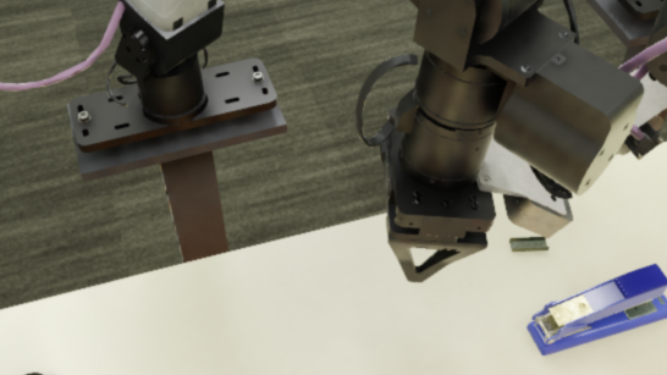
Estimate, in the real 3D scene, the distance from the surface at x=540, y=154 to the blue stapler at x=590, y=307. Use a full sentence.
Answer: Measured point to point, the surface at x=540, y=154 and the blue stapler at x=590, y=307 are 10.2 inches apart.
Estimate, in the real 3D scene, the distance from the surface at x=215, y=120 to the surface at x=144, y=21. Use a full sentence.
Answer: Measured point to point, the surface at x=215, y=120 and the surface at x=144, y=21 are 5.9 inches apart.
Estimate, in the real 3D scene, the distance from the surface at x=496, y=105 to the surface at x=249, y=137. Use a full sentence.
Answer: Measured point to point, the surface at x=496, y=105 and the surface at x=249, y=137 are 15.5 inches apart.
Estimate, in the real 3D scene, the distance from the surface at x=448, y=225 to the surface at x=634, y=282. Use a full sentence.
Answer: Measured point to point, the surface at x=448, y=225 and the surface at x=634, y=282 are 9.1 inches apart.
